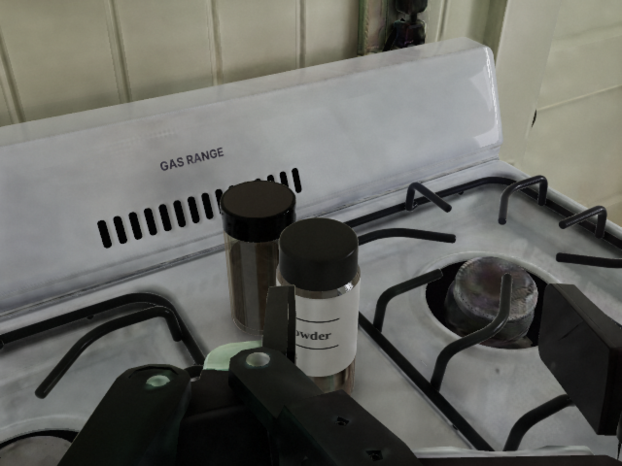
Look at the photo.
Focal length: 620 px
(1) Would you say the stove grate @ [434, 397] sits under 30 cm away from the camera? Yes or no?
Solution: no
(2) Which of the surface at [174, 332] or the surface at [336, 298] is the shorter distance from the camera? Answer in a sentence.
Solution: Of the surface at [174, 332] and the surface at [336, 298], the shallower in depth is the surface at [336, 298].
(3) In terms of depth, which comes first from the camera: the surface at [234, 179] or the surface at [293, 33]? Answer in a sentence.
Solution: In the depth comparison of the surface at [234, 179] and the surface at [293, 33], the closer one is the surface at [234, 179].
(4) Length of the straight line joining the stove grate @ [434, 397] and the surface at [524, 215]? Reply in plain English.
Solution: Straight-line distance, the stove grate @ [434, 397] to the surface at [524, 215]: 25.5 cm.
(5) Estimate the camera's range to the surface at [428, 258]. Answer in a sentence.
Solution: The surface at [428, 258] is at a depth of 50.8 cm.
(6) Find the depth of the surface at [535, 101]. Answer in a sentence.
Solution: The scene depth at the surface at [535, 101] is 75.4 cm.
